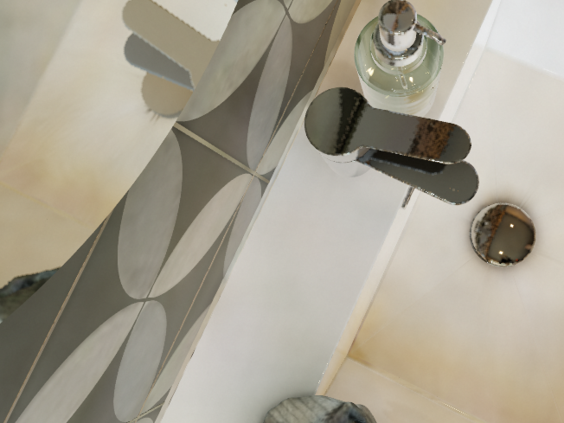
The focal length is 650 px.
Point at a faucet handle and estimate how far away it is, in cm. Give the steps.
Location: (349, 124)
Endpoints: (304, 124), (460, 126)
Span in the image = √((460 - 304)² + (126 - 124)²) = 156 px
Physical span ≈ 11.3 cm
Distance from the camera = focal length × physical span / span in the image = 650 × 11.3 / 156 = 47.1 cm
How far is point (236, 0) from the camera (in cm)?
34.7
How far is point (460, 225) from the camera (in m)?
0.724
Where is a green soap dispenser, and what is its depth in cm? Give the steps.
Location: (396, 75)
Endpoints: (354, 46), (442, 64)
Span in the image = √((442 - 354)² + (64 - 46)²) = 90 px
Physical span ≈ 7.0 cm
Distance from the camera = focal length × physical span / span in the image = 650 × 7.0 / 90 = 50.6 cm
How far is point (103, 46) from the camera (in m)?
0.252
